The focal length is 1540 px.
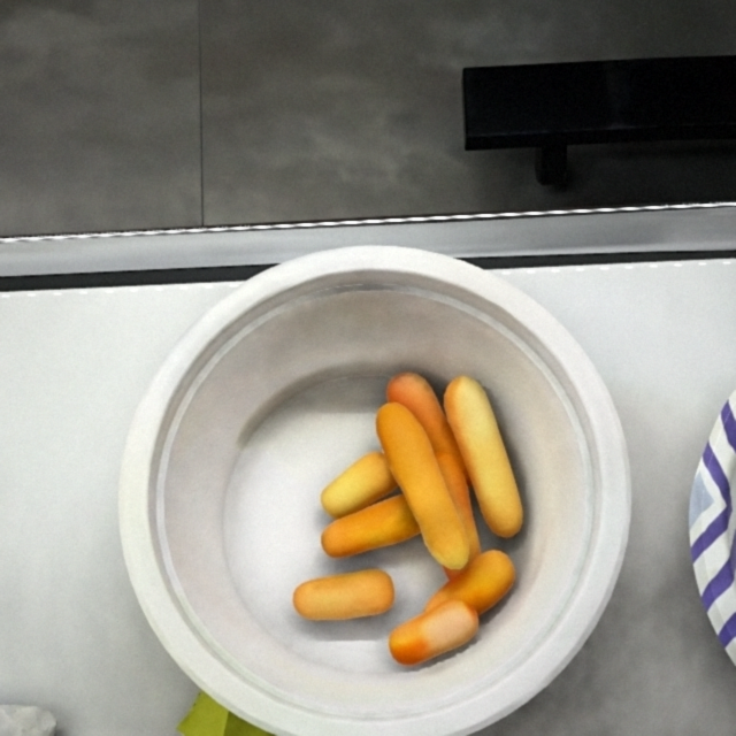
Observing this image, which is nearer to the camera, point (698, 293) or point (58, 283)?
point (698, 293)

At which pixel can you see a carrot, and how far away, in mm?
(462, 391), 502 mm

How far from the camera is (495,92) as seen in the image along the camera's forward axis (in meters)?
1.37

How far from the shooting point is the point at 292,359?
51.2 centimetres

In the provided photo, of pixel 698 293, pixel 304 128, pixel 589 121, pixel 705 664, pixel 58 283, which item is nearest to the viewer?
pixel 705 664

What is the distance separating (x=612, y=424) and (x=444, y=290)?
0.224 feet

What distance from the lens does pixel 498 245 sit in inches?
23.82

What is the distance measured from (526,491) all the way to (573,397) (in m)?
0.05

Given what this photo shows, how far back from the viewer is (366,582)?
0.49m

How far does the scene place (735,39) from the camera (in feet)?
5.00

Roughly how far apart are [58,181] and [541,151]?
1.521 feet

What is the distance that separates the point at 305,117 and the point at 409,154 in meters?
0.11

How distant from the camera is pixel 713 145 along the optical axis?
1.49 meters

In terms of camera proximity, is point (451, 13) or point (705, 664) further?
point (451, 13)

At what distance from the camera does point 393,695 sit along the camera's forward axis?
0.47m

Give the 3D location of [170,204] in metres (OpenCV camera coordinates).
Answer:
(-0.189, -0.157, 1.476)

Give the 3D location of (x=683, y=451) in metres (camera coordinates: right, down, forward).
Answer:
(0.108, 0.029, 0.526)

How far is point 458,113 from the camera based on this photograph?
150.3 centimetres
